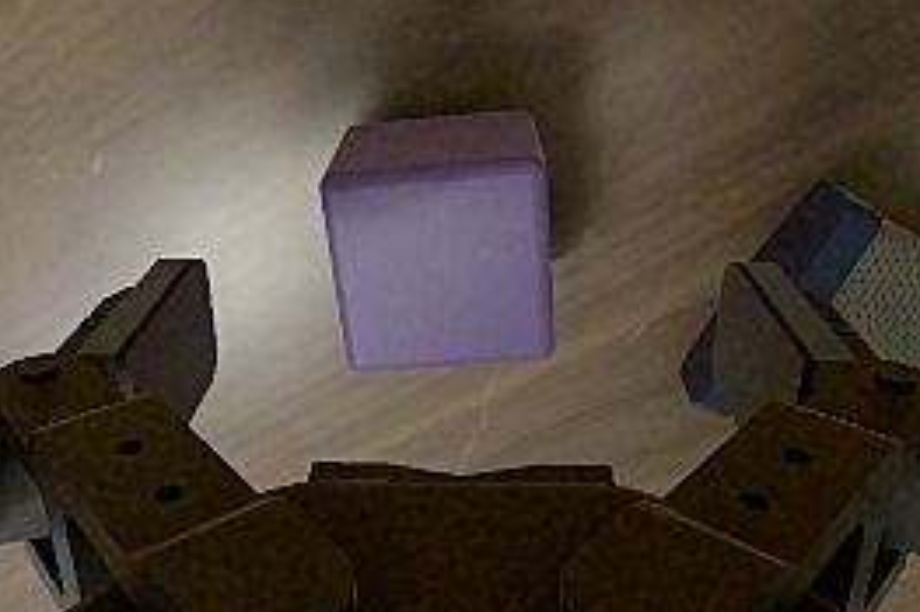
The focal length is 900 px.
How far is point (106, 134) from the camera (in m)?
0.200
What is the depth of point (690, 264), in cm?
21.0
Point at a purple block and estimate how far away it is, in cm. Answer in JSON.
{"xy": [404, 243], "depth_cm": 16.5}
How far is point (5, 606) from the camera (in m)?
0.262
